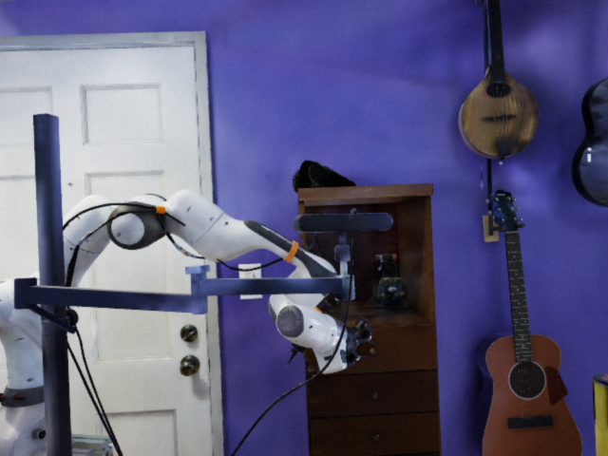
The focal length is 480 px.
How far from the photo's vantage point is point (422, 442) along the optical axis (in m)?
1.316

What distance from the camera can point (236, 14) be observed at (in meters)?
1.730

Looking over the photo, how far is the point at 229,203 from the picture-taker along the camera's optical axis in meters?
1.731

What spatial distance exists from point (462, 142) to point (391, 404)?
0.967m

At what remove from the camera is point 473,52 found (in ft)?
5.707

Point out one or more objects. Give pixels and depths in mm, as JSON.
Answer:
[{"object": "dark rounded container", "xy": [392, 295], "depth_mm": 1538}, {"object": "mandolin", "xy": [514, 109], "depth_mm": 1604}, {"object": "acoustic guitar", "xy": [536, 412], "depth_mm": 1591}, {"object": "yellow post", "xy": [604, 406], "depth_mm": 1031}]

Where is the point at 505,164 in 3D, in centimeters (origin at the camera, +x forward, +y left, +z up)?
(174.2, -74.2, 23.2)

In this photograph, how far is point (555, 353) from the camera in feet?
5.270

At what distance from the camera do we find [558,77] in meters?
1.743

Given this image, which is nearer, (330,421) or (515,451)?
(330,421)

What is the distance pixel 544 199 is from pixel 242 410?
1344 millimetres

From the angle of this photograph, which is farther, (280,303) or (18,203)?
(18,203)

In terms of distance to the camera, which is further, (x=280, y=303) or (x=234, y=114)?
(x=234, y=114)

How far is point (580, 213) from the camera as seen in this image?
1.745m

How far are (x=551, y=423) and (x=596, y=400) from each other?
61.5cm

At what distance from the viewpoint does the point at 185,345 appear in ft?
5.677

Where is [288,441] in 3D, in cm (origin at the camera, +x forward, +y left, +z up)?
(173.6, 5.6, -77.0)

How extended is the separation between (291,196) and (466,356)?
0.871 meters
